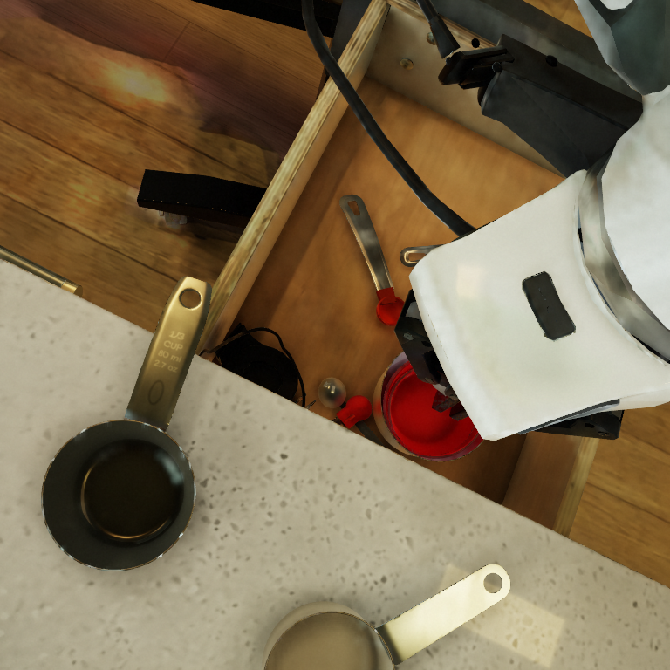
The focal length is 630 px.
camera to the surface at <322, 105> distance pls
Around 16.8 inches.
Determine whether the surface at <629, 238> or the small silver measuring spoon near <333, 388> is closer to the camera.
The nearer one is the surface at <629, 238>.
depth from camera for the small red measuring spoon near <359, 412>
18.0 inches, roughly.
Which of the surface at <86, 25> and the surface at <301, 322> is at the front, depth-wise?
It's the surface at <301, 322>.
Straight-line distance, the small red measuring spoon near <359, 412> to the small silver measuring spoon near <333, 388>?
About 1.0 inches.
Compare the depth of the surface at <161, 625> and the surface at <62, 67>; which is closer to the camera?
The surface at <161, 625> is nearer the lens.
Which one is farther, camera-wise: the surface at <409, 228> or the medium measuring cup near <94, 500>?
The surface at <409, 228>, I'd say.
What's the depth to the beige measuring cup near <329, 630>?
Depth: 11.4 inches.
